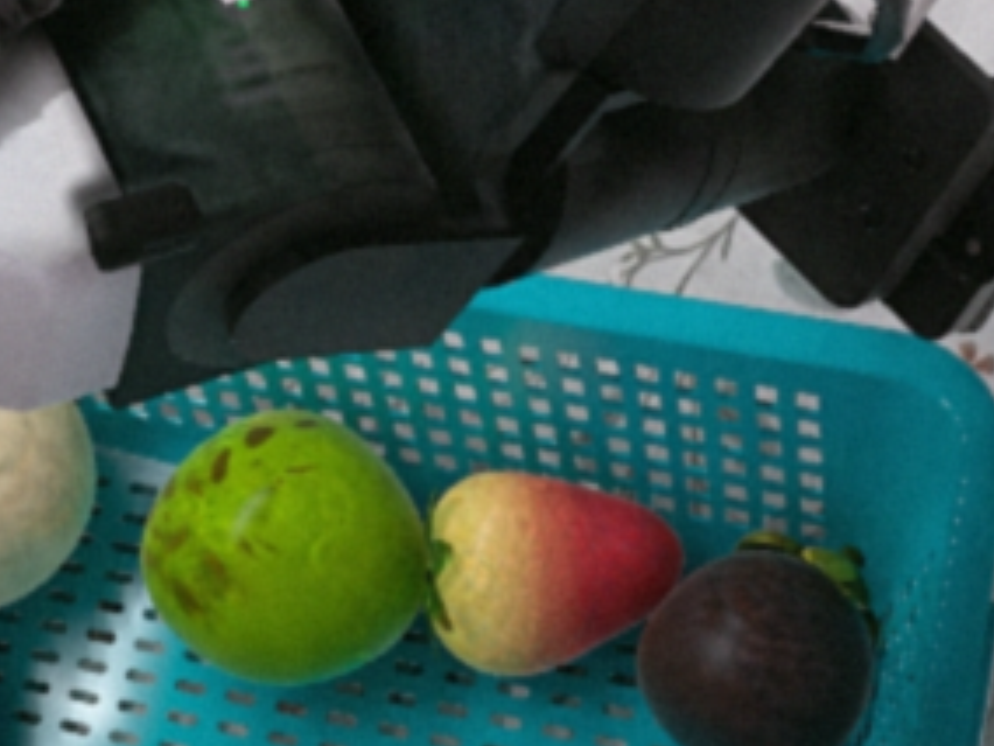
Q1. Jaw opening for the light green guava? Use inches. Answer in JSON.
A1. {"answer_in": 2.9}

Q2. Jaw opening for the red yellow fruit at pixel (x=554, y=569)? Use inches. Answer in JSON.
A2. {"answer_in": 2.8}

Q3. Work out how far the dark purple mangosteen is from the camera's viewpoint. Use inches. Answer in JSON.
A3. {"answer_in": 31.3}

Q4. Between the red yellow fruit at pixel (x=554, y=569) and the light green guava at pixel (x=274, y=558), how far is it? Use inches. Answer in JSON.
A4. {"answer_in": 3.0}

